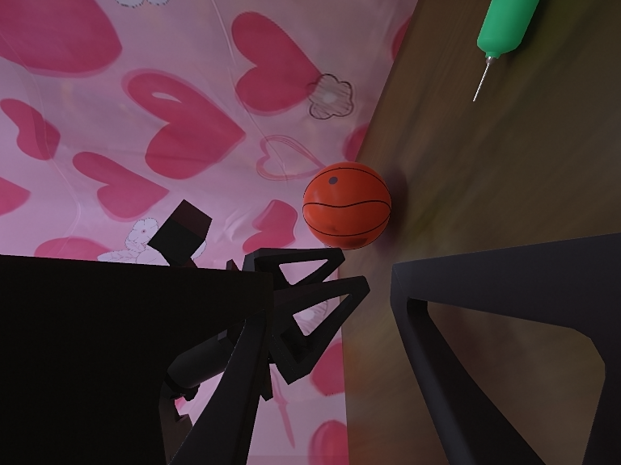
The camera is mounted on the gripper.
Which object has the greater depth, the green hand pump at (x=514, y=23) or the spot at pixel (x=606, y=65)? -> The green hand pump at (x=514, y=23).
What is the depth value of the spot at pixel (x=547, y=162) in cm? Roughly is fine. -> 17 centimetres.
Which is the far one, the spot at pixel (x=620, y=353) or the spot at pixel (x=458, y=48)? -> The spot at pixel (x=458, y=48).
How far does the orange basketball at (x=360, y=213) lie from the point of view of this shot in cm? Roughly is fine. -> 33 centimetres.
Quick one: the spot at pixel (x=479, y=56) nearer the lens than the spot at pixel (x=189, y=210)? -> No.
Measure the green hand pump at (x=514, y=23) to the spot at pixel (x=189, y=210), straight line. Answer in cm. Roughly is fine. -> 26 centimetres.
